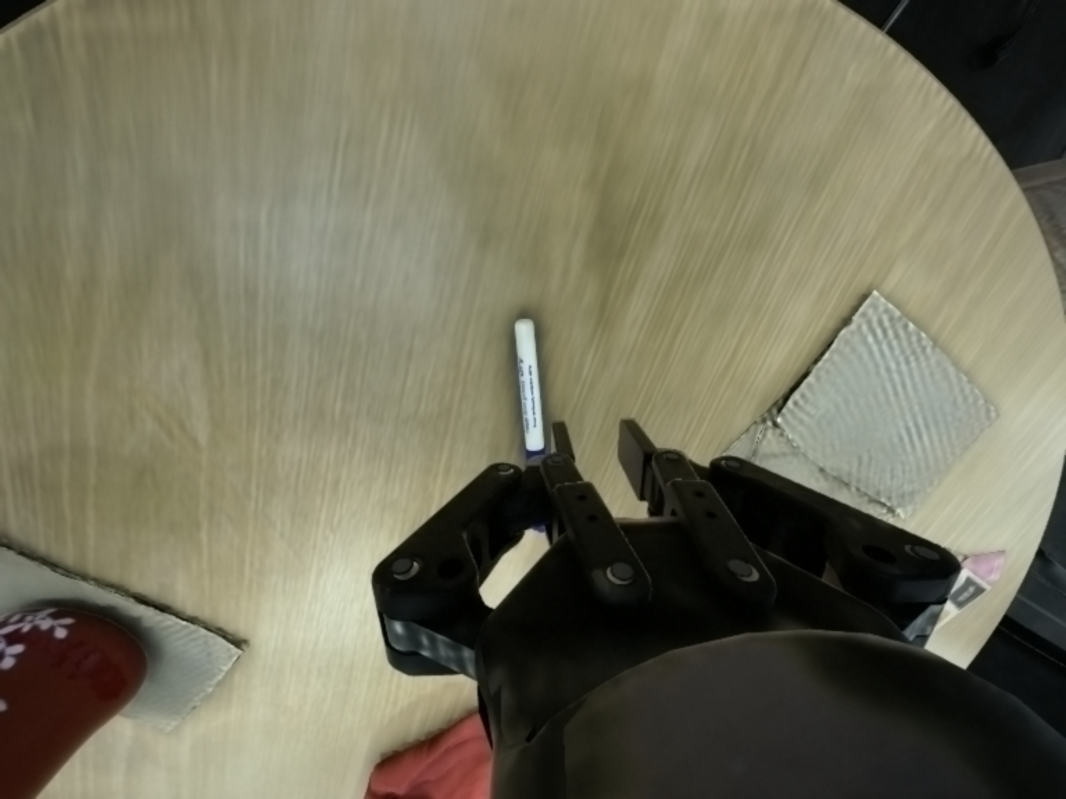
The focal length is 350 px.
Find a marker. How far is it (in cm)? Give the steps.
Position in the image: (532, 415)
Opposite edges: (523, 319), (535, 450)
Size in the image = sqrt((535 - 523)^2 + (450 - 319)^2) = 132 px
Real size: about 7.7 cm
Distance = focal length * real size / size in the image = 350 * 7.7 / 132 = 20.4 cm
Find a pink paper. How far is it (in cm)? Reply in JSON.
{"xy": [982, 568], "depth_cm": 31.0}
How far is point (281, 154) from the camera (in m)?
0.158
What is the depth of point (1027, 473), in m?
0.281
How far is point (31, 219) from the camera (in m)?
0.156
